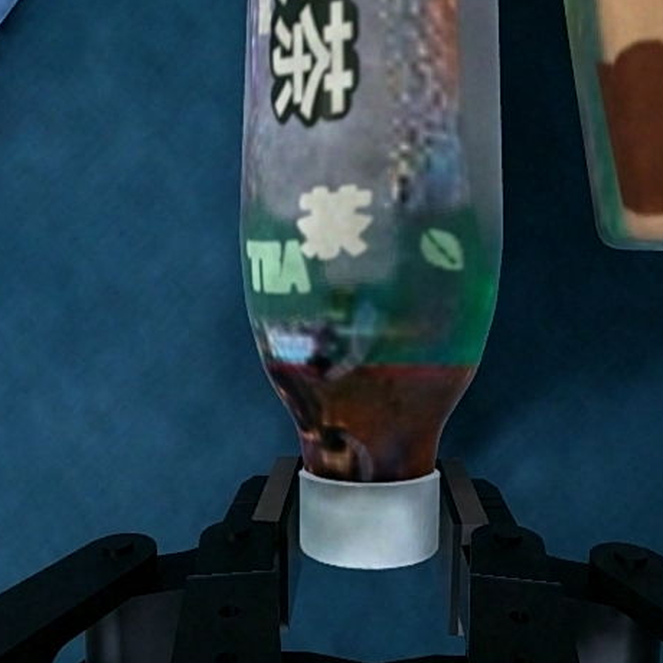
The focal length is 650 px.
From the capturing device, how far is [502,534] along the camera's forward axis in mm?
107

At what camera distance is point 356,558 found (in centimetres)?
12.7

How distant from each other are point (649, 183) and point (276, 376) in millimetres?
76

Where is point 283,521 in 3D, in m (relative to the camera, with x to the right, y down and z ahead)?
(-0.009, 0.034, 0.118)

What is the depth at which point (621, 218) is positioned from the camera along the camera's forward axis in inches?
3.96

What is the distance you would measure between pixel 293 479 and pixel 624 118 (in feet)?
0.30

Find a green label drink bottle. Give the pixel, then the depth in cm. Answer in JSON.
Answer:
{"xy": [320, 195], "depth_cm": 11.7}

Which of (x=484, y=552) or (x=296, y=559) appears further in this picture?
(x=296, y=559)

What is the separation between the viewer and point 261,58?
0.421 ft

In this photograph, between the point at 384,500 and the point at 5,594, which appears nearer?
the point at 5,594

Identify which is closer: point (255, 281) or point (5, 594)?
point (5, 594)

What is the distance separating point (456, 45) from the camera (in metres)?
0.12

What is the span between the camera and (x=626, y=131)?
94 millimetres

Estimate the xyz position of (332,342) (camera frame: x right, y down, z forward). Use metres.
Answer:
(0.000, 0.002, 0.119)

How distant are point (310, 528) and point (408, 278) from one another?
0.06 meters

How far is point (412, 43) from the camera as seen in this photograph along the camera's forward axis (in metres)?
0.12

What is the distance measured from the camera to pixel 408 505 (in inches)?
5.04

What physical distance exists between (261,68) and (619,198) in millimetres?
72
